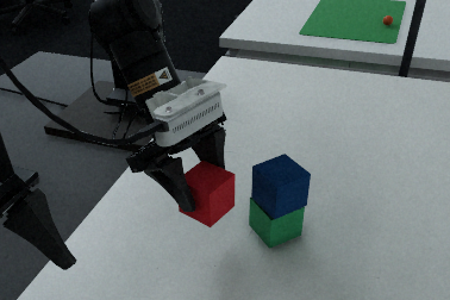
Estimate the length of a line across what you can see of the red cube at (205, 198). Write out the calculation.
Real size ≈ 7.0 cm
Opposite edges: (196, 220), (220, 166)
Size in the image = √((220 - 196)² + (220 - 166)²) = 59 px
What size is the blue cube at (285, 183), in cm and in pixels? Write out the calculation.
Real size ≈ 8.2 cm
Opposite edges: (251, 197), (310, 174)
Size in the image = √((310 - 251)² + (197 - 174)²) = 63 px
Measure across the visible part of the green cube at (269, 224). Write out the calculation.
Real size ≈ 7.0 cm
Opposite edges: (248, 221), (302, 230)
Size in the image = √((302 - 248)² + (230 - 221)²) = 55 px
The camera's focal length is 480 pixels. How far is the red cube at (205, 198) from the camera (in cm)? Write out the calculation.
Distance = focal length · real size / size in the image = 480 · 7.0 / 59 = 56.9 cm
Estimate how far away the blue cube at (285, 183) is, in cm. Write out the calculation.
Distance = focal length · real size / size in the image = 480 · 8.2 / 63 = 62.5 cm
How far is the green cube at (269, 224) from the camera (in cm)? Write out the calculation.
Distance = focal length · real size / size in the image = 480 · 7.0 / 55 = 61.1 cm
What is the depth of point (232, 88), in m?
0.964
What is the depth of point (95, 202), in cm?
76.8
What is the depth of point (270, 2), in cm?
134.9
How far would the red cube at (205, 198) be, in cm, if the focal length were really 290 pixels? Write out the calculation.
Distance = focal length · real size / size in the image = 290 · 7.0 / 59 = 34.4 cm
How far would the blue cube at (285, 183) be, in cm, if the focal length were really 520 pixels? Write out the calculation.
Distance = focal length · real size / size in the image = 520 · 8.2 / 63 = 67.7 cm
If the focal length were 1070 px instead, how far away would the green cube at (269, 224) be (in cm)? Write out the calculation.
Distance = focal length · real size / size in the image = 1070 · 7.0 / 55 = 136.2 cm
